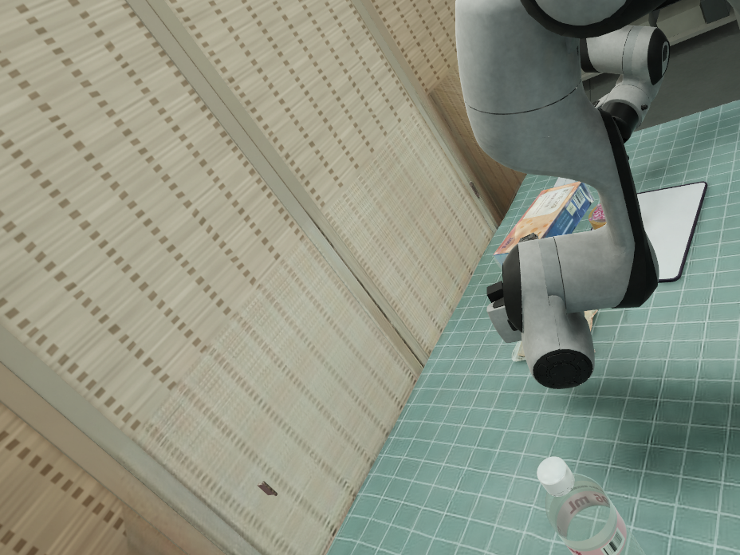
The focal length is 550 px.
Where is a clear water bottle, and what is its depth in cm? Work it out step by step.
Position in the image: (582, 513)
Endpoints: (568, 548), (619, 515)
Size in the image = √((619 - 568)² + (548 - 515)²) = 61 px
Actual size ≈ 6.3 cm
Distance from the camera = focal length · actual size / size in the image = 550 · 6.3 / 61 = 56.8 cm
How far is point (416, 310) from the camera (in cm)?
120.6
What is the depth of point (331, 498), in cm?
94.4
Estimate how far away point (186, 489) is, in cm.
76.8
